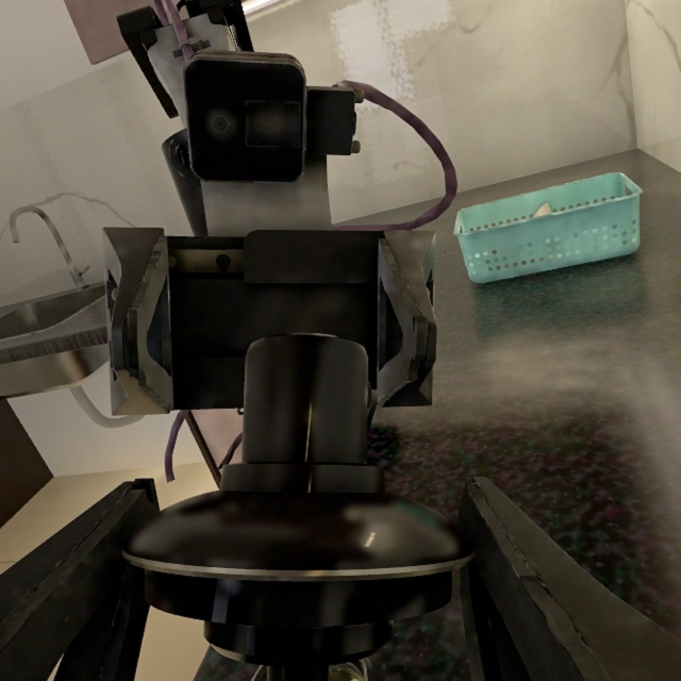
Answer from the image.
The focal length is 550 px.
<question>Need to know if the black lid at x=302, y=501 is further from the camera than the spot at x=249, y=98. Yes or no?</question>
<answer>No.</answer>
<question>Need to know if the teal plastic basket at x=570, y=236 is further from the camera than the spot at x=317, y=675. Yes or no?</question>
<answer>Yes.</answer>
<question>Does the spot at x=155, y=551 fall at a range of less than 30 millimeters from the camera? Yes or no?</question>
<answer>No.</answer>
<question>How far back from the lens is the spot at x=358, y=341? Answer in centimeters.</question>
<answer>Roughly 22.1 centimeters.</answer>
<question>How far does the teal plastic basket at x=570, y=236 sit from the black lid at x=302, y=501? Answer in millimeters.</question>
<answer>My estimate is 814 millimeters.</answer>
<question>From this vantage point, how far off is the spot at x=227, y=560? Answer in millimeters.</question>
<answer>66 millimeters from the camera.</answer>
